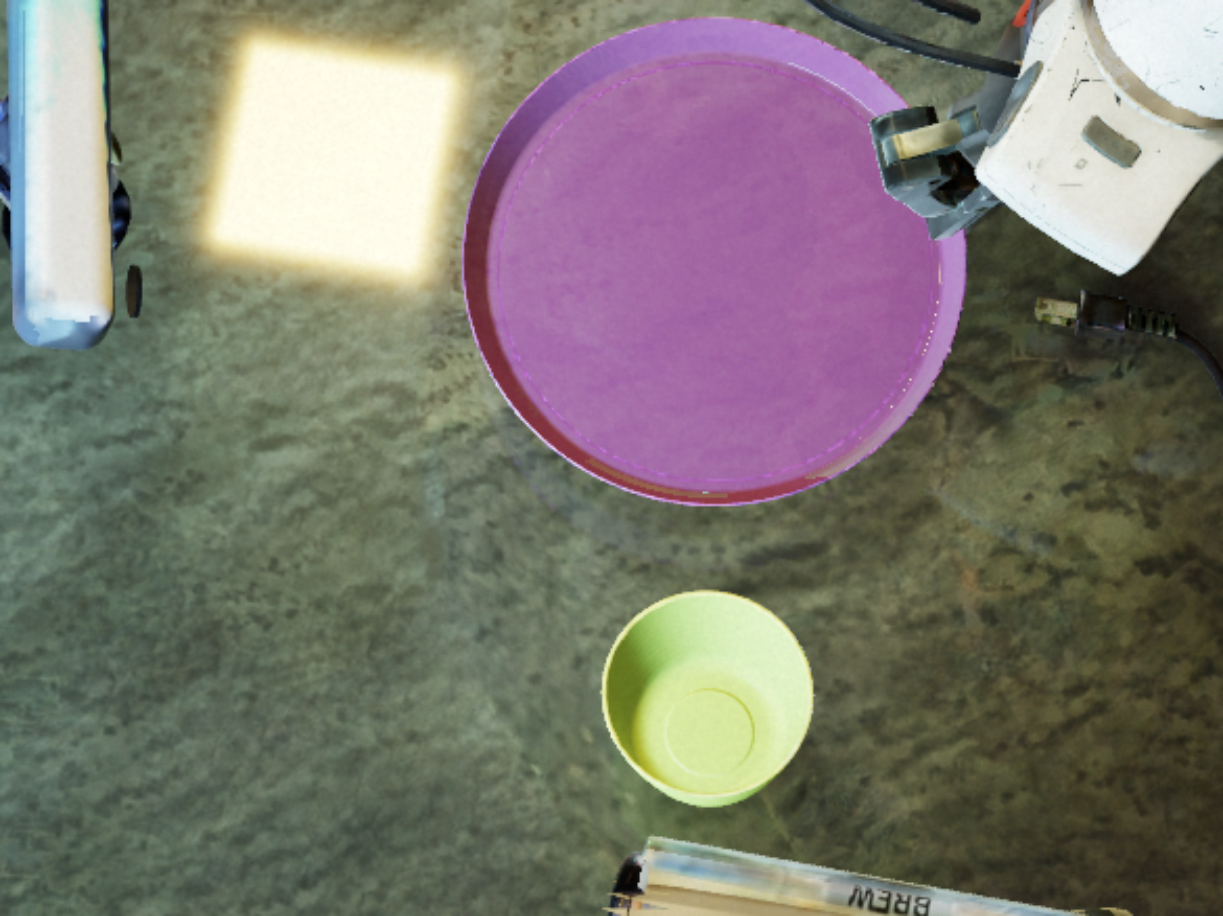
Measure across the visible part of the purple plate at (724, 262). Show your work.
Physical span ≈ 18.4 cm
Opposite edges: (607, 40), (812, 487)
Apparent span = √((812 - 607)² + (487 - 40)²) = 492 px
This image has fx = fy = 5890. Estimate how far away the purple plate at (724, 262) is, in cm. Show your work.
Depth = focal length × physical span / apparent span = 5890 × 18.4 / 492 = 220.3 cm
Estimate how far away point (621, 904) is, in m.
1.833
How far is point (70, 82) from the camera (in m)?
2.010
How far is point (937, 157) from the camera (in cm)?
208.0
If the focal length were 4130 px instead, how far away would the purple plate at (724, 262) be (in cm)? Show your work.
Depth = focal length × physical span / apparent span = 4130 × 18.4 / 492 = 154.5 cm
